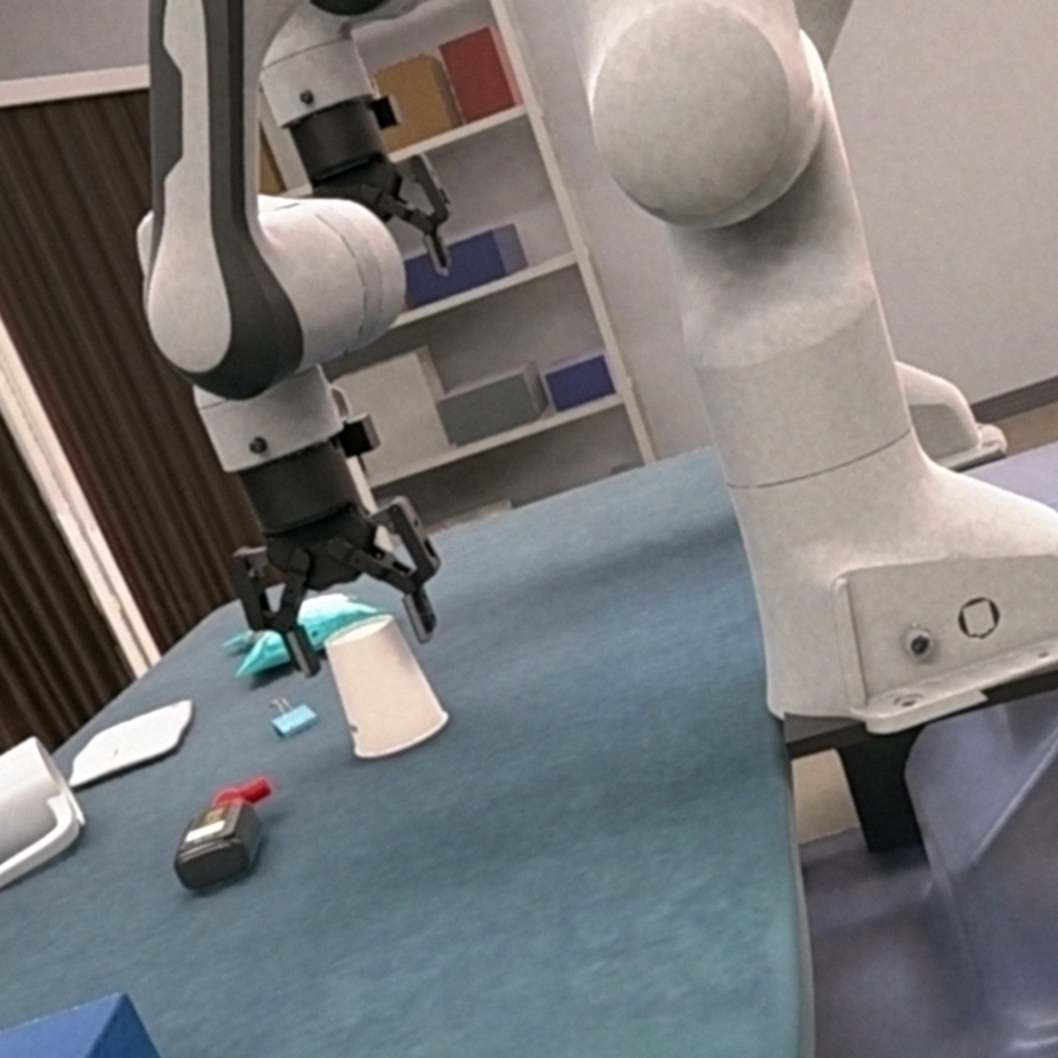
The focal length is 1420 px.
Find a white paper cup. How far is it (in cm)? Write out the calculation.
Position in the image: (379, 647)
Edges: (341, 699), (421, 672)
Span in pixels = √((421 − 341)² + (699 − 672)²) = 84 px
Physical span ≈ 6.1 cm
Distance from the camera = focal length × physical span / span in pixels = 1420 × 6.1 / 84 = 103.1 cm
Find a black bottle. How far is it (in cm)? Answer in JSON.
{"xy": [216, 847], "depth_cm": 90.0}
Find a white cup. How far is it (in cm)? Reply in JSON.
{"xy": [9, 794], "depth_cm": 108.7}
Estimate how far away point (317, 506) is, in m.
0.989
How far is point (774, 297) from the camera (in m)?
0.758
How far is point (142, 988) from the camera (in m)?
0.800
